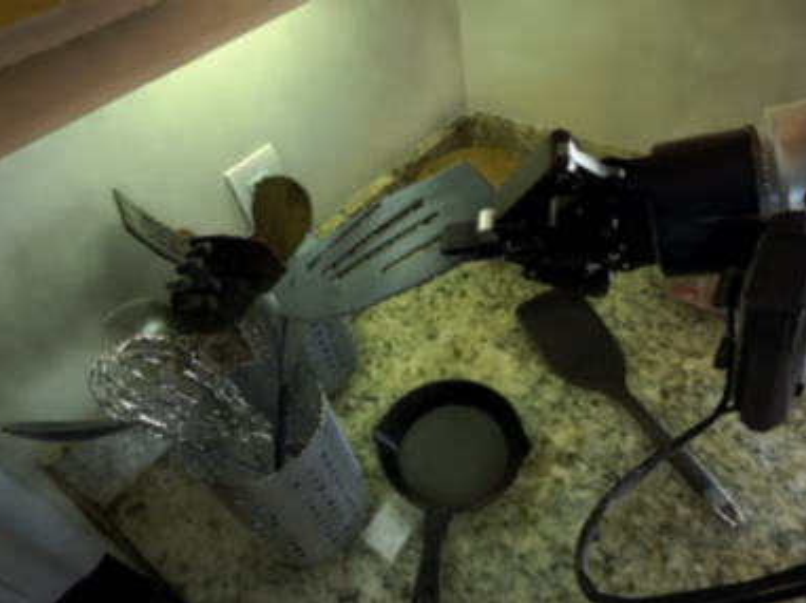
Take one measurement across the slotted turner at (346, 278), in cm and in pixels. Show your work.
True size ~ 19.8 cm
Opposite edges: (264, 330), (493, 186)
Size in the image = sqrt((493 - 264)**2 + (330 - 186)**2) = 271 px
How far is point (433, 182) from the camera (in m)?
0.391
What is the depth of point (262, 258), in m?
0.483
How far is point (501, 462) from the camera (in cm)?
59.2
